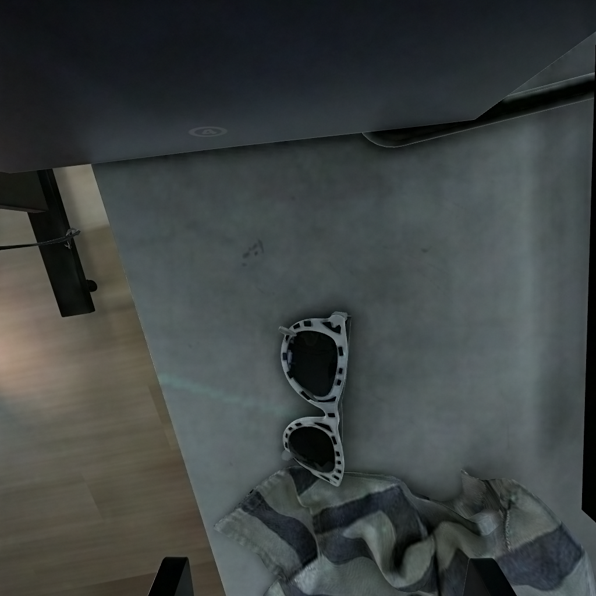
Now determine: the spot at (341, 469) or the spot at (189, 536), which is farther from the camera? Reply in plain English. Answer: Of the spot at (341, 469) and the spot at (189, 536), the one sitting further away is the spot at (189, 536).
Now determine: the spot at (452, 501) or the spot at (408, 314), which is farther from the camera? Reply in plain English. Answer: Of the spot at (452, 501) and the spot at (408, 314), the one sitting further away is the spot at (452, 501).
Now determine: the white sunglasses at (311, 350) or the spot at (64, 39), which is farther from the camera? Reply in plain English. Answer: Of the white sunglasses at (311, 350) and the spot at (64, 39), the one sitting further away is the white sunglasses at (311, 350).
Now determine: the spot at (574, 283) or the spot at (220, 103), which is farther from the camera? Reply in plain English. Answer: Of the spot at (574, 283) and the spot at (220, 103), the one sitting further away is the spot at (574, 283).
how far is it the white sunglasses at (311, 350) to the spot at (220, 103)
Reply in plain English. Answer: The spot at (220, 103) lies at a distance from the white sunglasses at (311, 350) of about 13.2 cm.
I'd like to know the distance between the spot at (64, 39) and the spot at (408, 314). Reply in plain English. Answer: Straight-line distance, the spot at (64, 39) to the spot at (408, 314): 19.2 cm.
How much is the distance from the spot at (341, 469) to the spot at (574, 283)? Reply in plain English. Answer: The spot at (341, 469) and the spot at (574, 283) sit about 19.7 cm from each other.
